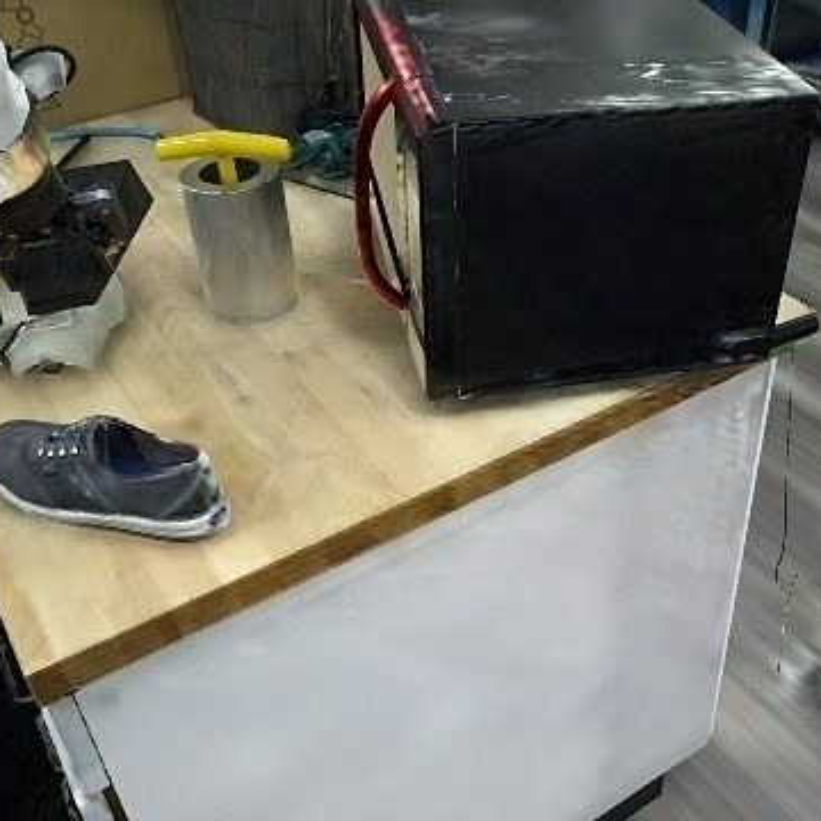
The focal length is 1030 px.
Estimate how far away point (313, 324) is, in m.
1.097
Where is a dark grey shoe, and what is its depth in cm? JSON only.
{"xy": [35, 470], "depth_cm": 85.3}
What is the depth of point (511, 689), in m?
1.172
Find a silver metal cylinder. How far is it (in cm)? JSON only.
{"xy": [263, 290], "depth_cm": 108.1}
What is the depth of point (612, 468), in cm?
106.7
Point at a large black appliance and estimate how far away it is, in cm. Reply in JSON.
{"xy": [516, 119], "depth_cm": 79.7}
